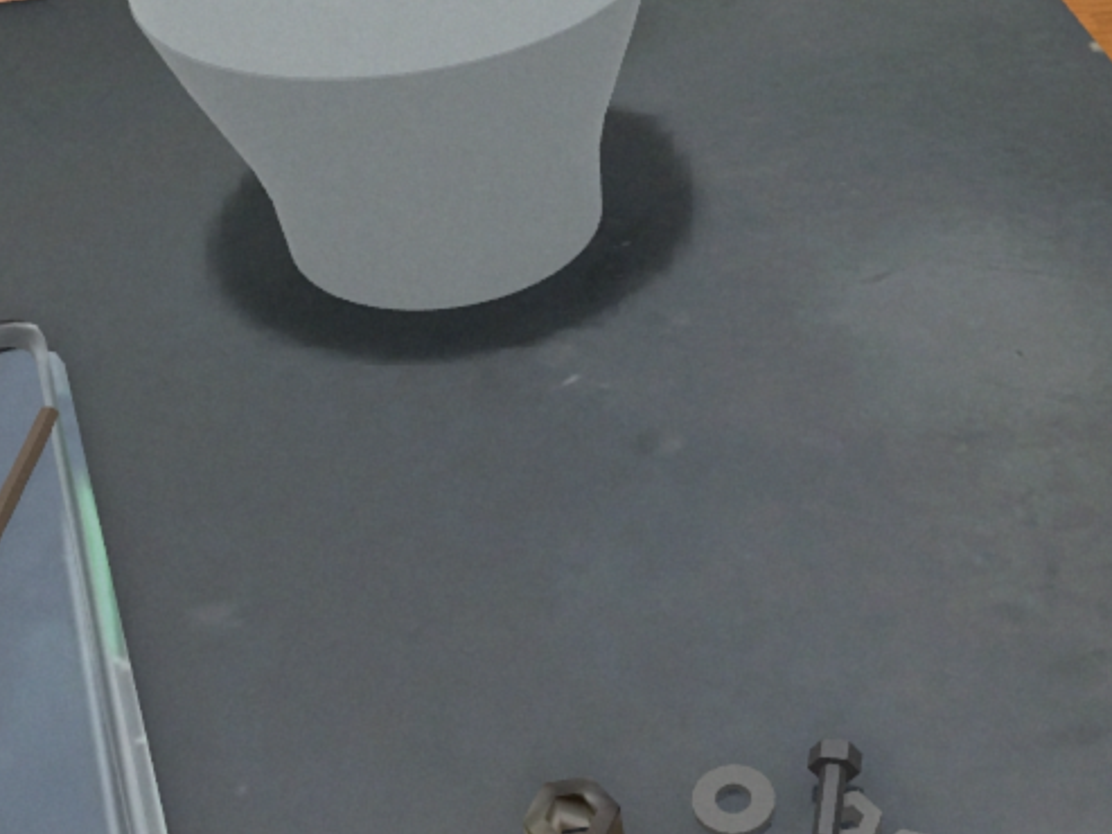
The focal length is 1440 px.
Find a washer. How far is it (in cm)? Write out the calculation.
Position in the image: (756, 783)
Edges: (693, 801), (775, 801)
Span in pixels = 775 - 693 = 82 px
True span ≈ 1.6 cm
Distance from the camera = focal length * true span / span in pixels = 1440 * 1.6 / 82 = 28.1 cm
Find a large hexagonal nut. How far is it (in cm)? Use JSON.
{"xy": [589, 803], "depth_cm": 26.6}
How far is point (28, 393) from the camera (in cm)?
37.3
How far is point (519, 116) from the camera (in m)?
0.348
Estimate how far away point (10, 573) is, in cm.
32.7
